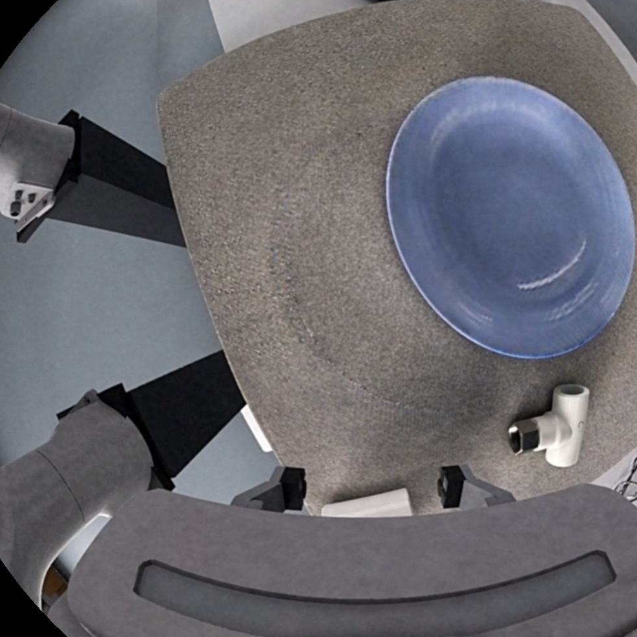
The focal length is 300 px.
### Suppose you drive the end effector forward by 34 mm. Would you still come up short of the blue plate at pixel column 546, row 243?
yes

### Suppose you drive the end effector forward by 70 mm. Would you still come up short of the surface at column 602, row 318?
no

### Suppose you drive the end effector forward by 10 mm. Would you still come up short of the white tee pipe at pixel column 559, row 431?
yes

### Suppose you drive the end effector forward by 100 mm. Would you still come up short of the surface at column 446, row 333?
no

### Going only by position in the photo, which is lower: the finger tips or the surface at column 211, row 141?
the finger tips

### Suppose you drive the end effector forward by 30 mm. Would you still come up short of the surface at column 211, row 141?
yes

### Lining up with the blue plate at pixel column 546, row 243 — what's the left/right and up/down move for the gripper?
128 mm to the right, 133 mm up

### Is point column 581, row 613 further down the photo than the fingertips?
yes

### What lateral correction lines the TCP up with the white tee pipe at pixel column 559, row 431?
136 mm to the right

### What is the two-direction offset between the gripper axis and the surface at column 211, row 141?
120 mm to the left, 213 mm up

